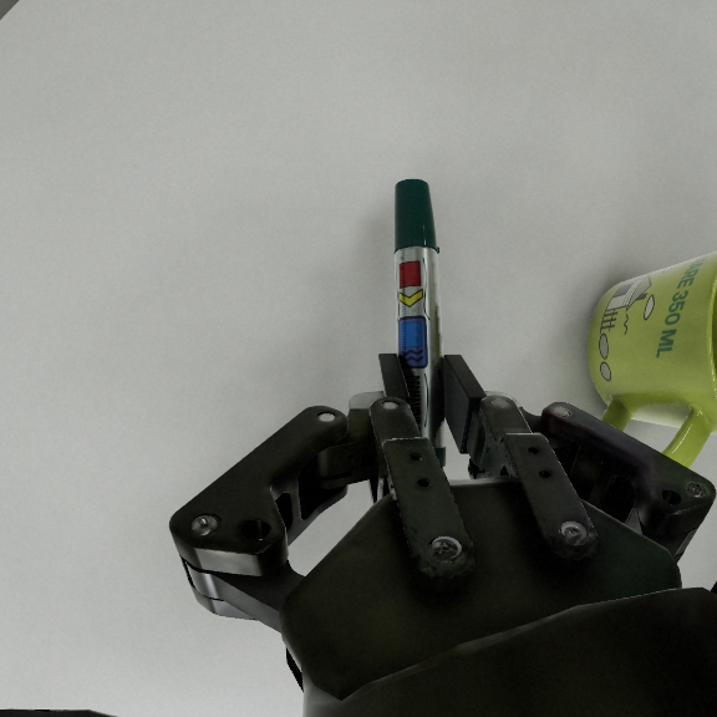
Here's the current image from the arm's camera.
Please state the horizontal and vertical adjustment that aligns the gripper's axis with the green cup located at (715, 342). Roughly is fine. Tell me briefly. Roughly 19cm right and 1cm up.
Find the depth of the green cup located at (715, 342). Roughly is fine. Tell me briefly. About 19cm.
